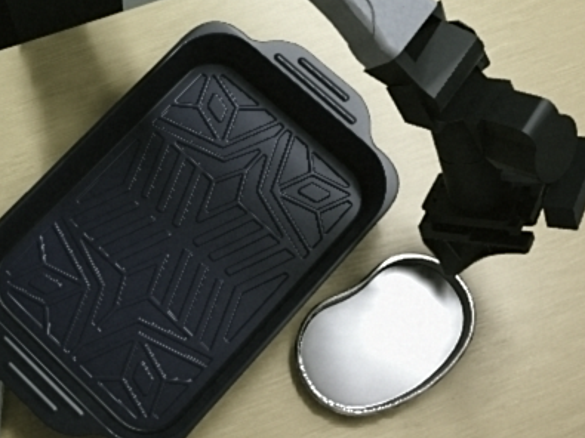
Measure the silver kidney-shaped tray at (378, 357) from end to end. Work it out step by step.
True span ≈ 19.6 cm
Opposite edges: (308, 389), (467, 285)
Apparent span = sqrt((467 - 308)^2 + (389 - 285)^2) = 190 px
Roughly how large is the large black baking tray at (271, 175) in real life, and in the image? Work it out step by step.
True span ≈ 45.7 cm
Opposite edges: (20, 400), (342, 79)
Apparent span = sqrt((342 - 20)^2 + (400 - 79)^2) = 455 px
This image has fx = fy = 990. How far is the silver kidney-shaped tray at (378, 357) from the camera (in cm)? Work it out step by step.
Depth = focal length * true span / apparent span = 990 * 19.6 / 190 = 102.1 cm
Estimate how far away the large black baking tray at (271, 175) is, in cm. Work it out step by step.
Depth = focal length * true span / apparent span = 990 * 45.7 / 455 = 99.4 cm
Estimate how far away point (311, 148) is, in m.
1.08
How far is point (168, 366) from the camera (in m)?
1.01
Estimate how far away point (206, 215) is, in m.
1.06
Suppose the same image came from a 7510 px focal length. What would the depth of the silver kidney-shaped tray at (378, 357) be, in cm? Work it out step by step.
Depth = focal length * true span / apparent span = 7510 * 19.6 / 190 = 774.7 cm
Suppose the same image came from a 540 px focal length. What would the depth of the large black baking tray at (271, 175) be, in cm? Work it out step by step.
Depth = focal length * true span / apparent span = 540 * 45.7 / 455 = 54.2 cm
